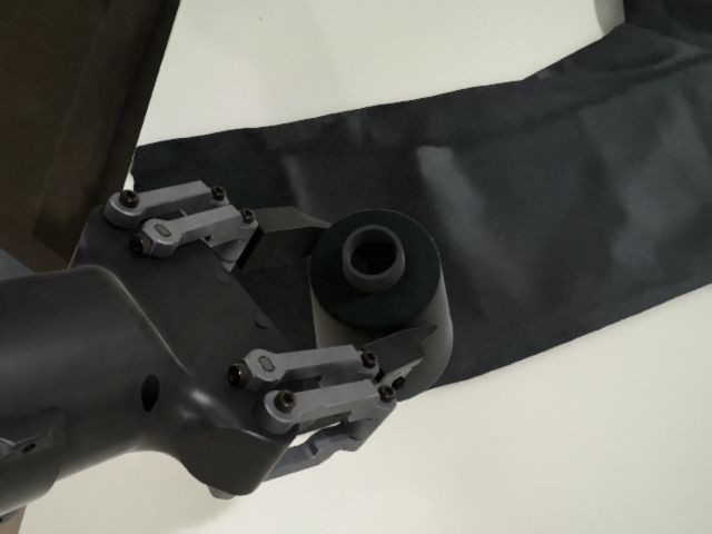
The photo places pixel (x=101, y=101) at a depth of 882 mm.
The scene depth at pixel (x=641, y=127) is 523 mm.
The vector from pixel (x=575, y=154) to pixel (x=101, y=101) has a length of 632 mm.
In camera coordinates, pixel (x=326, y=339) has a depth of 285 mm.
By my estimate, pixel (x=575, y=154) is 519 mm from the camera.
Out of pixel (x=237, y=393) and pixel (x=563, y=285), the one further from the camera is pixel (x=563, y=285).
